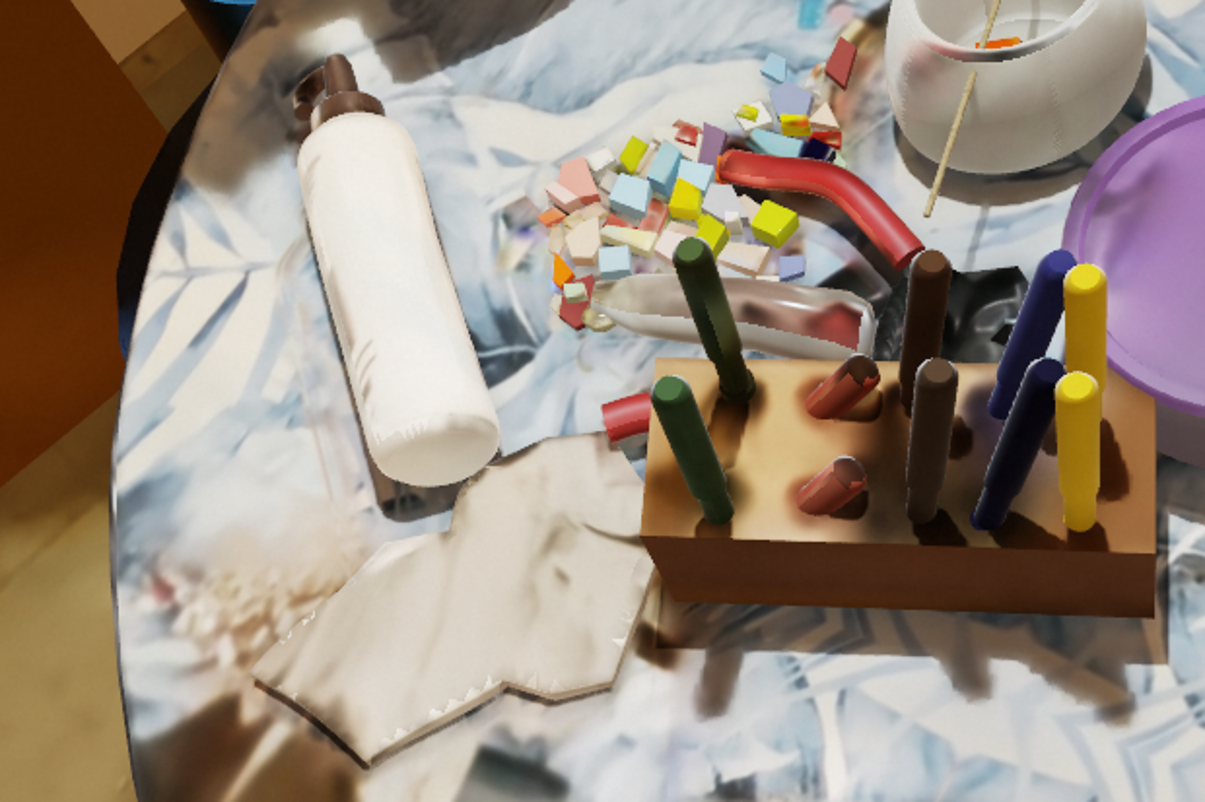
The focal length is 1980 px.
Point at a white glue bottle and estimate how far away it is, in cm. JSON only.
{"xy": [383, 243], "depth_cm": 88.4}
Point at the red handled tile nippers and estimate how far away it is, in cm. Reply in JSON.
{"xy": [836, 183], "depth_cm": 88.1}
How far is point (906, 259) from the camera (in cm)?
86.9
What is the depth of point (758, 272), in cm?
89.8
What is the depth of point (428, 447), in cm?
85.3
